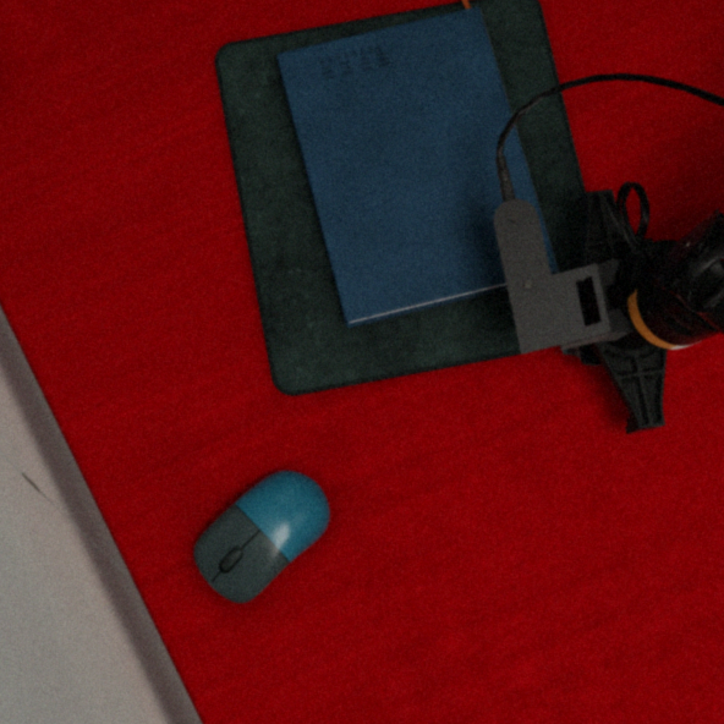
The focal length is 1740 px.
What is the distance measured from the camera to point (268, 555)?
1.175 metres

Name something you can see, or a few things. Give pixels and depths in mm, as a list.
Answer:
- blue notebook (387, 226): 1245 mm

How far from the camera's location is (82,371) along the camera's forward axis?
124.3 centimetres

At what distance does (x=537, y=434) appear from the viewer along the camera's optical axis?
123.2 cm

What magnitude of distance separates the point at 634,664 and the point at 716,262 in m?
0.356

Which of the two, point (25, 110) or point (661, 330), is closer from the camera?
point (661, 330)

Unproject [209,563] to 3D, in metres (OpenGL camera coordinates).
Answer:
(-0.104, -0.137, -1.188)

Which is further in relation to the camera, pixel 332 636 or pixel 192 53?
pixel 192 53

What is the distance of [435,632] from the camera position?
119.8 cm

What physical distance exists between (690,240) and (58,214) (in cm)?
48.8

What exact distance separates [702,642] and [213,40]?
56.5 cm

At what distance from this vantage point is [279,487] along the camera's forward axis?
118.8cm

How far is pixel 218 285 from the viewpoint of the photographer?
4.129ft

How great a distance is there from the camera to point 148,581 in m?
1.206

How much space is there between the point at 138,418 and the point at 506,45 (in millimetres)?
391

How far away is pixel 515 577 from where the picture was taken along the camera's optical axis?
1.207m

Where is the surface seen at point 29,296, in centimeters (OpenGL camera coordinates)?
(-24.0, 4.7, -125.7)

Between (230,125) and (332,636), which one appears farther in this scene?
(230,125)
